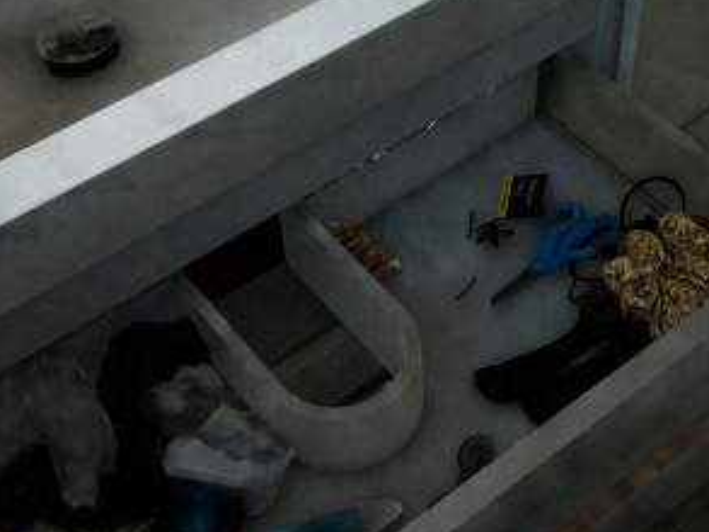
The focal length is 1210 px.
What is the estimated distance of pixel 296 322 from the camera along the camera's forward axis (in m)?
1.027

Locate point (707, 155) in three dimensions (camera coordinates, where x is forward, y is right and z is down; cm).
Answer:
(96.5, 28.6, -8.9)

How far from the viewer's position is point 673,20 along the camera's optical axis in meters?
1.023

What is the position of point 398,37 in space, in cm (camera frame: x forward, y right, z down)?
(82.2, 3.0, -15.7)

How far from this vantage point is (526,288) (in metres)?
0.977

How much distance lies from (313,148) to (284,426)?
7.94 inches

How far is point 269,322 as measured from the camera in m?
1.029

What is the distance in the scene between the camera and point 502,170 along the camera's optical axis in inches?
41.76

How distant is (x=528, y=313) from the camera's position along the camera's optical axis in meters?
0.962

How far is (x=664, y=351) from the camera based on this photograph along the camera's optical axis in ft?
2.327

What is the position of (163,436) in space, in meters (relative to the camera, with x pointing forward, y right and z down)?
(0.899, -0.140, 0.125)

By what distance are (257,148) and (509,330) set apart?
270mm

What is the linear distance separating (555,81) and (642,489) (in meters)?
0.403

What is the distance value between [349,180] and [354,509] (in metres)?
0.279

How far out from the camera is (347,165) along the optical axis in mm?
918

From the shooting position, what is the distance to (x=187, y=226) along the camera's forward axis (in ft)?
2.790
